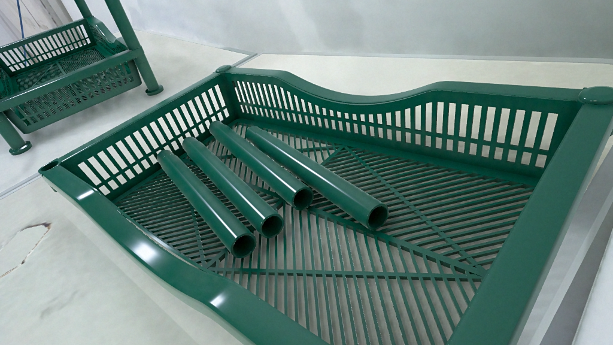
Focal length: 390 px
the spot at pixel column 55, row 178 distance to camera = 34 cm
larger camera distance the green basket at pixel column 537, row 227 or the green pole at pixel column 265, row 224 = the green pole
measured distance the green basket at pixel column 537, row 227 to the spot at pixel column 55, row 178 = 37 cm
